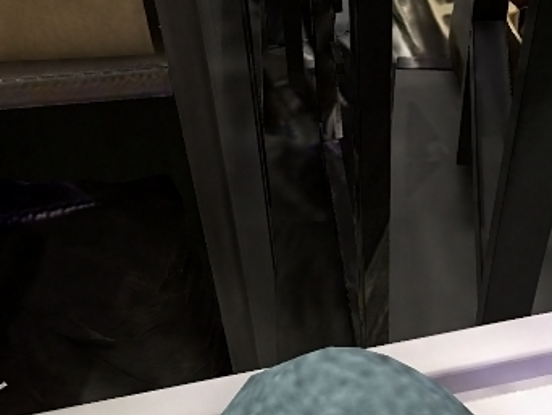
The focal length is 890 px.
Of point (10, 118) and point (315, 401), the more distant from the viewpoint is point (10, 118).
The straight-line distance between point (318, 31) and point (315, 401) is 119.2 centimeters.
The estimated depth of point (318, 31) from the camera is 129.6 centimeters.
The camera is separated from point (183, 286) by 85.3 centimeters.
The distance separating point (551, 97) and point (183, 286) is roughly 37.3 centimeters.
